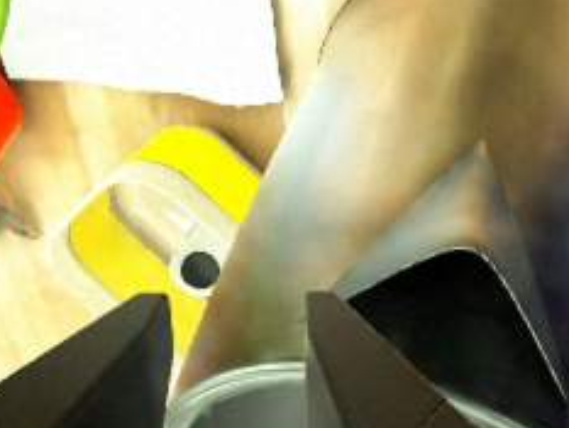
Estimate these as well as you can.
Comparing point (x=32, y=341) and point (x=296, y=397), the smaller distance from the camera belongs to point (x=296, y=397).
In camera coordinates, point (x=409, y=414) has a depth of 62 millimetres.
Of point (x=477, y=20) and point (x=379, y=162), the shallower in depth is point (x=379, y=162).
